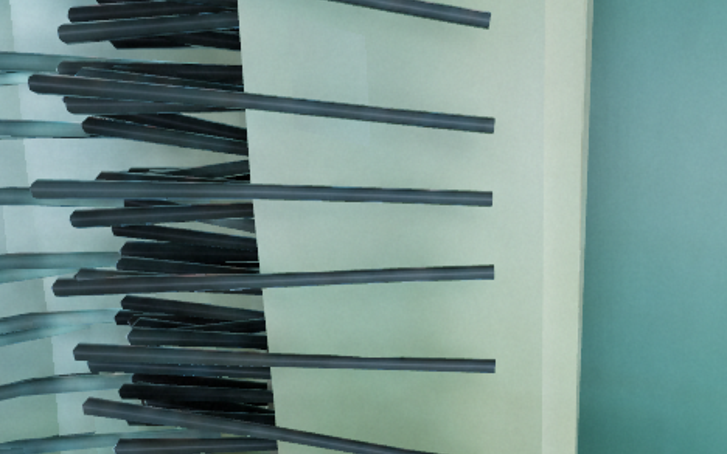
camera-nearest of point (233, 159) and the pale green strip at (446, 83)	pale green strip at (446, 83)
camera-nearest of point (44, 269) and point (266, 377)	point (266, 377)
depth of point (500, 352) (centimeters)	8.1
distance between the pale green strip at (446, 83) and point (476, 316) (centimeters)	2.2
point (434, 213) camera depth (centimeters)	7.9
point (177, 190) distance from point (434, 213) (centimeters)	2.4
